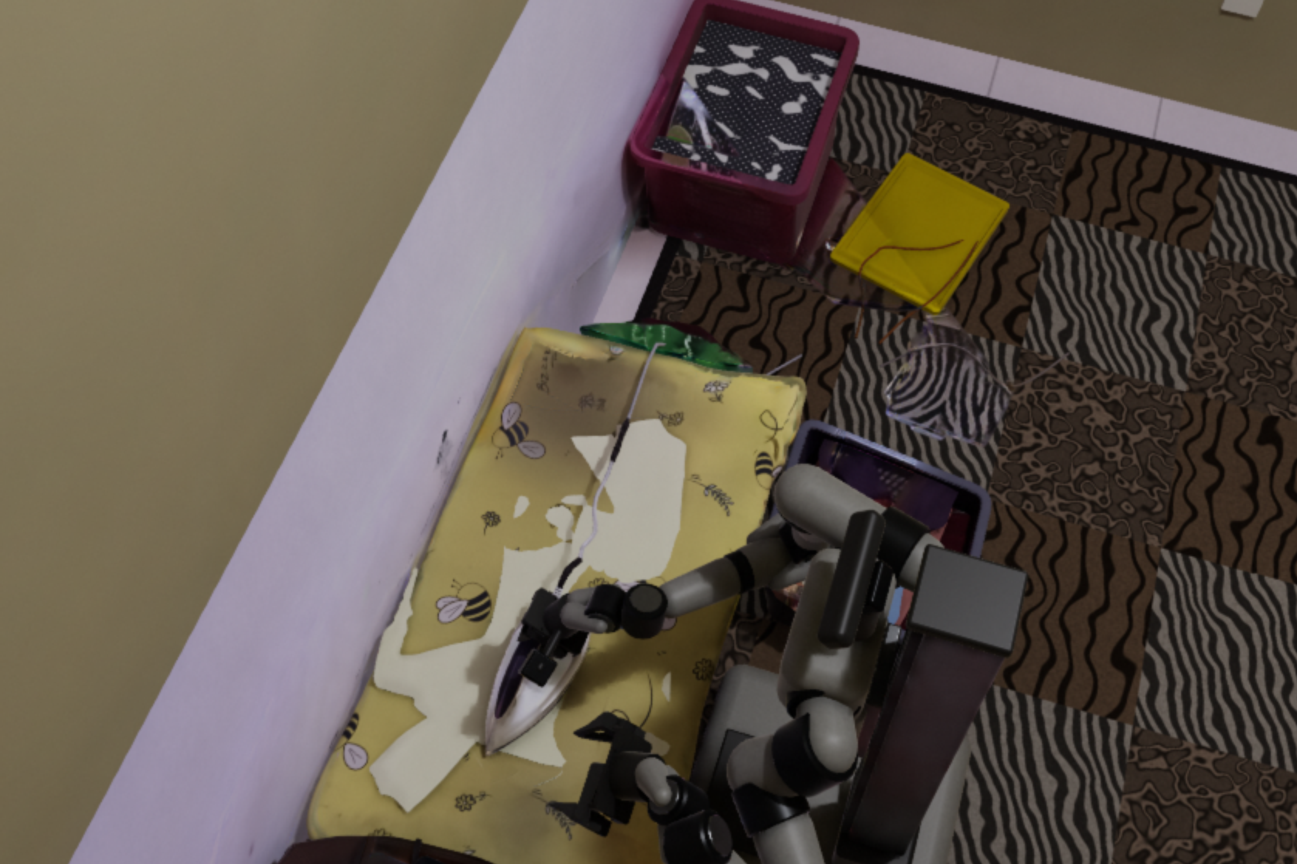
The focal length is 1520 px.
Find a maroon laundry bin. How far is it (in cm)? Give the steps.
Pixel: (699, 192)
Edges: (703, 245), (769, 7)
Span in pixels = sqrt((769 - 703)^2 + (245 - 7)^2) = 247 px
Physical span ≈ 57.1 cm
Distance = focal length * physical span / span in pixels = 1520 * 57.1 / 247 = 351.4 cm
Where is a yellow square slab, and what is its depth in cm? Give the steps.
Pixel: (951, 204)
Edges: (870, 199), (970, 266)
Span in pixels = sqrt((970 - 870)^2 + (266 - 199)^2) = 120 px
Physical span ≈ 29.4 cm
Distance = focal length * physical span / span in pixels = 1520 * 29.4 / 120 = 372.4 cm
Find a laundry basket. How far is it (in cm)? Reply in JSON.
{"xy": [809, 436], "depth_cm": 306.7}
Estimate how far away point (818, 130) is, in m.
3.336
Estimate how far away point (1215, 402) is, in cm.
340.9
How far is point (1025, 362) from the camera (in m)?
3.435
